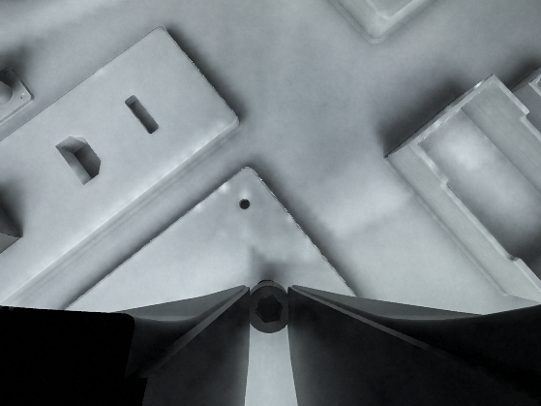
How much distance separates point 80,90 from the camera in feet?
0.379

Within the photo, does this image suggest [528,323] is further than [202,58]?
No

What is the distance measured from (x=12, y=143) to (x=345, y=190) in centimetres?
12.6

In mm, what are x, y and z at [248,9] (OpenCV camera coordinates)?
(-9, -81, 129)

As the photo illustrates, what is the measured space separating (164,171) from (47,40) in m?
0.078

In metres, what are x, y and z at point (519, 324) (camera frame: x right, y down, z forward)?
(0.011, 0.005, 0.015)

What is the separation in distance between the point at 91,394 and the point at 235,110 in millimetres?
116

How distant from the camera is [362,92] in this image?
127 millimetres

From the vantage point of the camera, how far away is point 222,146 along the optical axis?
0.404 feet

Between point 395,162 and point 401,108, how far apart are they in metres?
0.024

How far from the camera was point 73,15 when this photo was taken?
5.00 inches

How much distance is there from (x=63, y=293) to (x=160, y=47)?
9.9 centimetres

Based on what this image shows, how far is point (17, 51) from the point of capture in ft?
0.410

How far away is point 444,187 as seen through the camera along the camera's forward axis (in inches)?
4.17

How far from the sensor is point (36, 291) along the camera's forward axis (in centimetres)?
11.6

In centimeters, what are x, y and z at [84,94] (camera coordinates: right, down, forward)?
(-7.0, -4.1, 11.5)

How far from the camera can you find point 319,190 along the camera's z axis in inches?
4.82

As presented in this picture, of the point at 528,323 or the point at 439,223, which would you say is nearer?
the point at 528,323

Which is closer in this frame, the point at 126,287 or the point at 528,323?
the point at 528,323

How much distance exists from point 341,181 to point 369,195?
12 mm

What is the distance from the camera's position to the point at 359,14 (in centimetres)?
12.4
